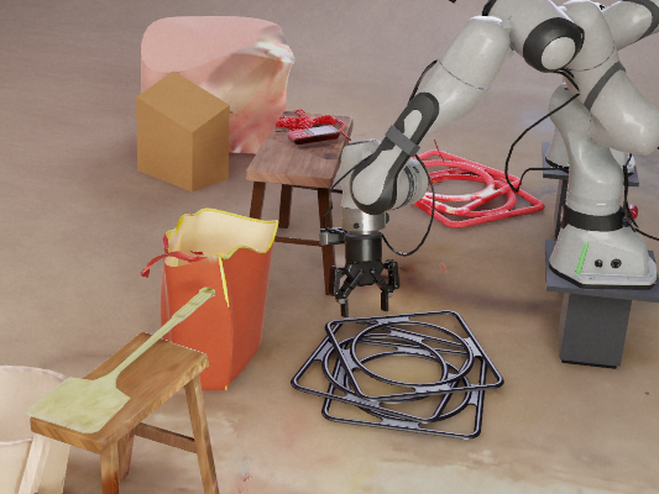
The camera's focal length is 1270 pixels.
Operator: Pick the nearer of the fly swatter at (83, 410) and the spot at (14, 182).
(A) the fly swatter at (83, 410)
(B) the spot at (14, 182)
Robot: (A) the fly swatter at (83, 410)
Operator: Of the spot at (335, 224) and the wooden stool at (160, 372), which is a longer way from the camera?
(A) the wooden stool at (160, 372)
(B) the spot at (335, 224)
Robot: (B) the spot at (335, 224)
Operator: Can you tell how far the spot at (533, 290) is from the camera?
(A) 31.9 m
(B) 6.7 m
(C) 14.6 m
(D) 3.1 m
Robot: (D) 3.1 m
Operator: how far away is the spot at (221, 166) from the camera in this shot
(A) 12.0 m
(B) 3.6 m
(C) 6.5 m
(D) 1.9 m
Robot: (B) 3.6 m
Operator: I'd like the distance from the camera to the spot at (438, 166).
(A) 3.8 m
(B) 8.0 m
Robot: (A) 3.8 m
Operator: Find out if the spot at (53, 392) is farther than 5 m from the camera
(A) No
(B) Yes
Robot: (A) No
Operator: What distance separates the spot at (207, 376) from the camera?
(A) 1.3 m
(B) 2.6 m
Robot: (B) 2.6 m
